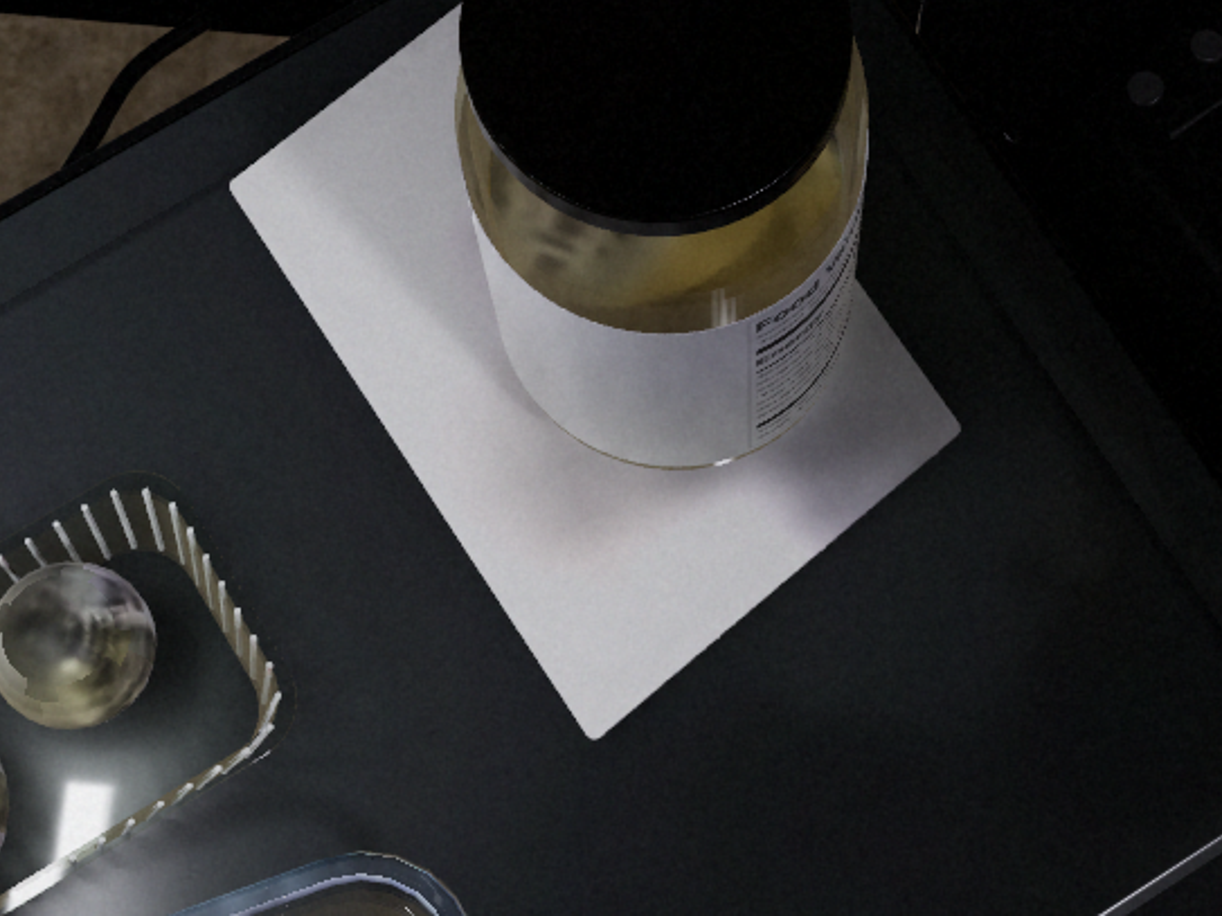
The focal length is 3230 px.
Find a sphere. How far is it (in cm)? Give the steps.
Position in the image: (82, 633)
Endpoints: (72, 563), (72, 729)
Apparent size = 729 − 563 = 166 px
Physical size ≈ 3.7 cm
Distance from the camera = focal length × physical size / apparent size = 3230 × 3.7 / 166 = 72.0 cm
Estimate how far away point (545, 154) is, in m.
0.602
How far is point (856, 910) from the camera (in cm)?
73.6
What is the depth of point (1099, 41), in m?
0.908
